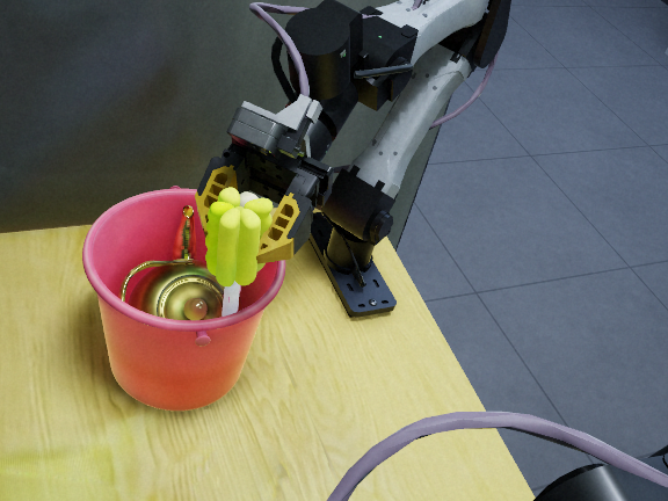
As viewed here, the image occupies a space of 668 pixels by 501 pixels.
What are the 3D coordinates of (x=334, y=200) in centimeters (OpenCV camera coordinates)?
(0.1, -6.5, 96.7)

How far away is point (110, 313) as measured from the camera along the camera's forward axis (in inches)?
29.77

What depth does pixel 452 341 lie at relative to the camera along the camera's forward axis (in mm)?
2056

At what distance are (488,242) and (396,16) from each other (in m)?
1.694

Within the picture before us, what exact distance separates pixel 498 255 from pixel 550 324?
0.288m

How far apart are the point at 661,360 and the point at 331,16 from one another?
1.855 metres

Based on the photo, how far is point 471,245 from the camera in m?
2.378

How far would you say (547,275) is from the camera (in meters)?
2.347

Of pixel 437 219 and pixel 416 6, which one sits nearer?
pixel 416 6

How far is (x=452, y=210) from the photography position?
8.173 ft

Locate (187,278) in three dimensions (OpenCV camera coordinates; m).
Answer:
(-0.162, 0.031, 0.831)

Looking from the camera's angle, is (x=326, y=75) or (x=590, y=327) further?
(x=590, y=327)

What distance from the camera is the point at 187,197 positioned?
863 mm

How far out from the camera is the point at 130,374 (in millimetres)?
812

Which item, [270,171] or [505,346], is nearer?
[270,171]

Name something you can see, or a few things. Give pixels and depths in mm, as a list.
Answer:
- yellow sponge brush [224, 253]: 642 mm
- gold metal pitcher [149, 302]: 813 mm

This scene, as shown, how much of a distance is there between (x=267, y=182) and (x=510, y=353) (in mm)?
1506

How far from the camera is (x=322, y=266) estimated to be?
1.076 m
